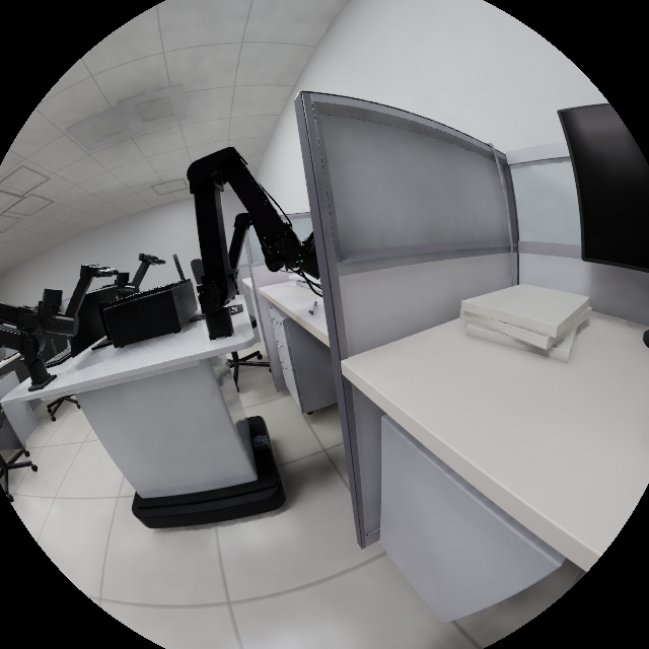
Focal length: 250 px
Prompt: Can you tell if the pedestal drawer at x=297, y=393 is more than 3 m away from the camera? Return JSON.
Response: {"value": false}

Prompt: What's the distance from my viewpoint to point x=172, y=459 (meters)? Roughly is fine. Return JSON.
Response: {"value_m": 0.66}

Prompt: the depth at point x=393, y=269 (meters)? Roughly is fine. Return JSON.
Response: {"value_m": 0.39}

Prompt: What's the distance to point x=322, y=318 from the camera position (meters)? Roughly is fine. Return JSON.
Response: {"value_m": 0.62}

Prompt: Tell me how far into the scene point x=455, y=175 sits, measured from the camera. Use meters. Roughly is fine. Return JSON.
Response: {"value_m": 0.42}

